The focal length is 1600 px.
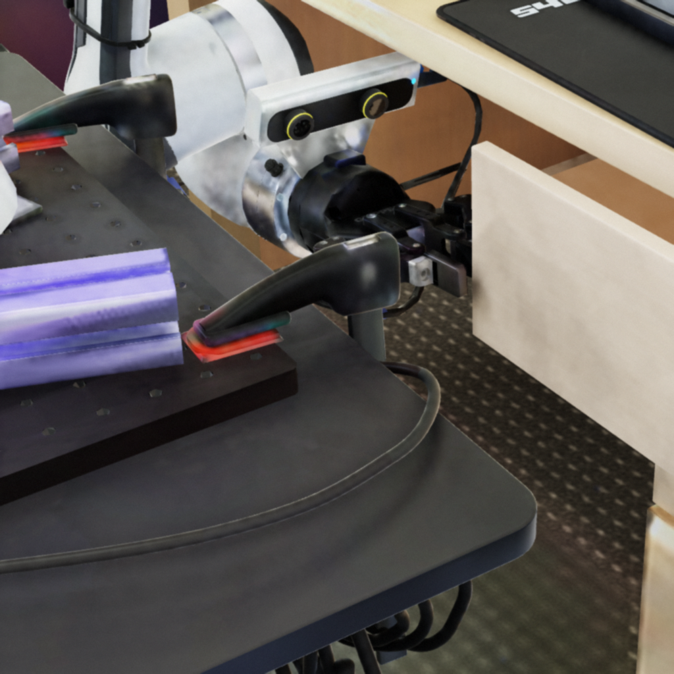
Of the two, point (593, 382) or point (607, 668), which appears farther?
point (607, 668)

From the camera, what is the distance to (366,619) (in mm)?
617

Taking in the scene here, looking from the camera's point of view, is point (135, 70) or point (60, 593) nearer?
point (60, 593)

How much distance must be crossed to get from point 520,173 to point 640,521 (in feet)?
2.969

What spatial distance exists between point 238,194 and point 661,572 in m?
0.448

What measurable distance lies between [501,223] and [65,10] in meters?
1.845

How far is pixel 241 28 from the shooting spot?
1.157 m

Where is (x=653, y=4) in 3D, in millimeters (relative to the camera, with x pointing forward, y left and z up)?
(966, -192, 201)

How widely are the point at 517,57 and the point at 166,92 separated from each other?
21.1 cm

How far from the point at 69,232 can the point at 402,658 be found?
34.93 inches

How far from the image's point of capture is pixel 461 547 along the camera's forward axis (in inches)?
24.92

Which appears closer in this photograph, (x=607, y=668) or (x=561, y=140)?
(x=607, y=668)

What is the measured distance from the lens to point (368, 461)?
68.2 cm

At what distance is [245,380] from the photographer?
28.04 inches

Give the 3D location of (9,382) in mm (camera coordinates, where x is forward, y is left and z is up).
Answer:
(703, 144, -20)

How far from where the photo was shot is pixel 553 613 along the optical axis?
165.2 centimetres

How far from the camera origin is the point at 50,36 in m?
2.678

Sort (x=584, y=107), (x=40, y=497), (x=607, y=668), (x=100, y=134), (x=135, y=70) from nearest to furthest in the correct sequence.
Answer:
(x=40, y=497) → (x=584, y=107) → (x=100, y=134) → (x=135, y=70) → (x=607, y=668)

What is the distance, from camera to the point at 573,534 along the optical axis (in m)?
1.754

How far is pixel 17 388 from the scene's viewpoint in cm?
71.3

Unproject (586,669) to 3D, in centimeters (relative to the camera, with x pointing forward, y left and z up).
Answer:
(158.3, -24.7, -32.9)

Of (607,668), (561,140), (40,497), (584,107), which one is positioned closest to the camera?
(40,497)

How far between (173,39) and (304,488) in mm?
559
